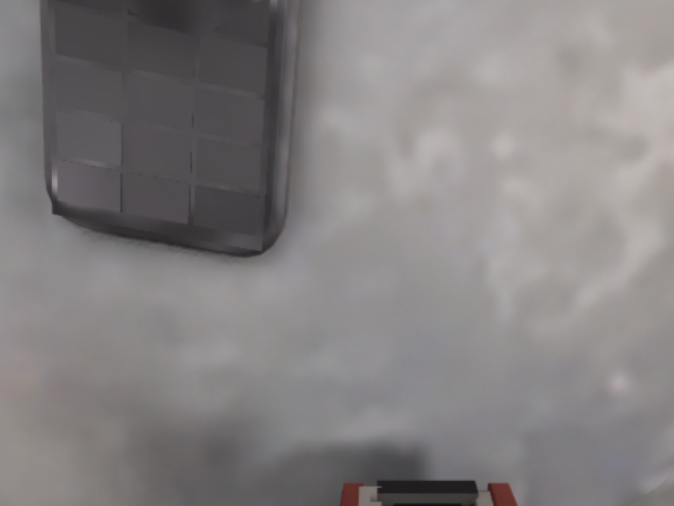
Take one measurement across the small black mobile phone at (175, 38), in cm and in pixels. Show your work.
True span: about 4.8 cm
Edges: (40, 38), (301, 38)
Span in the image = 301 - 40 = 261 px
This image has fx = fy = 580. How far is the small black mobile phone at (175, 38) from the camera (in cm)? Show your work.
Depth = focal length * true span / span in the image = 580 * 4.8 / 261 = 10.7 cm
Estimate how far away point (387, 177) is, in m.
0.125
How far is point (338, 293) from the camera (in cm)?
13.0
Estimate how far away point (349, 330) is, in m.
0.132
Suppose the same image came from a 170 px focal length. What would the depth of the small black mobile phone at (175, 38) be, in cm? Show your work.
Depth = focal length * true span / span in the image = 170 * 4.8 / 261 = 3.1 cm
